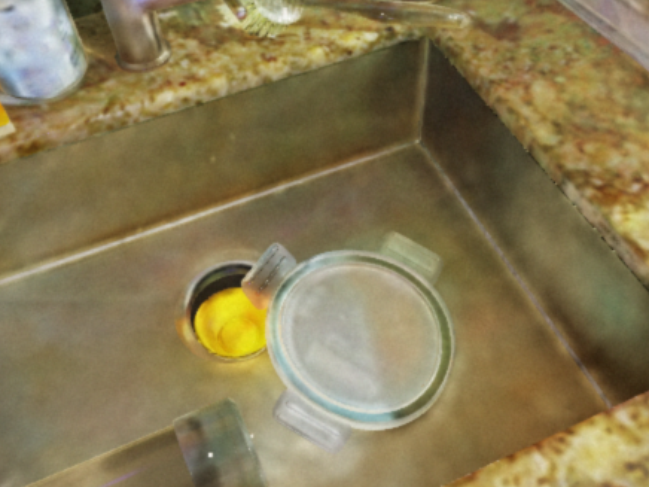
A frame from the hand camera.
Query: is the camera less than 260 millimetres away from point (645, 134)
Write 1 for yes and 0 for no.
Result: 0
Query: camera to point (366, 210) distance pls
Report lengths in millimetres. Tell me briefly.
Result: About 687 millimetres.
Query: Which one's nearer, the dish brush at (282, 12) or point (304, 478)? Tell me briefly.
Result: Point (304, 478), I think.
Query: What's the camera's distance to the round lid at (374, 338), in millimetres? Tell me briefly.
Result: Roughly 578 millimetres.
Query: is point (633, 390) closer than 400 millimetres to the camera
Write 1 for yes and 0 for no.
Result: 0
